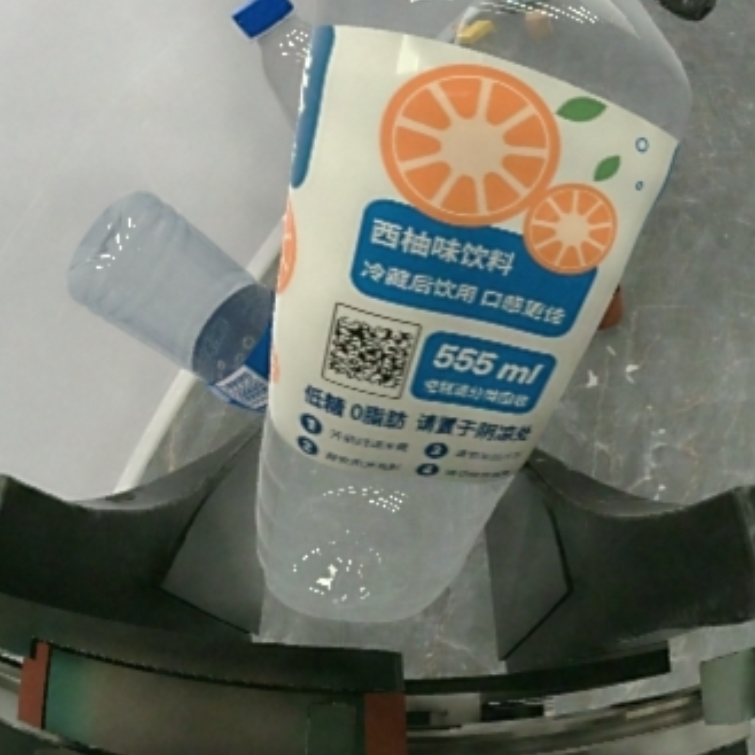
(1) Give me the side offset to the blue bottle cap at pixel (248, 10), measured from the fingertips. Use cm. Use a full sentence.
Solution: The lateral offset of the blue bottle cap at pixel (248, 10) from the gripper fingertips is 6.5 cm left.
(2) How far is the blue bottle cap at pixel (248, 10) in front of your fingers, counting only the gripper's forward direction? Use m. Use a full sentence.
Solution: The blue bottle cap at pixel (248, 10) lies ahead of the gripper tips, along the gripper axis, by 0.173 m.
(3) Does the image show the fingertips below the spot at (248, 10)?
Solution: Yes.
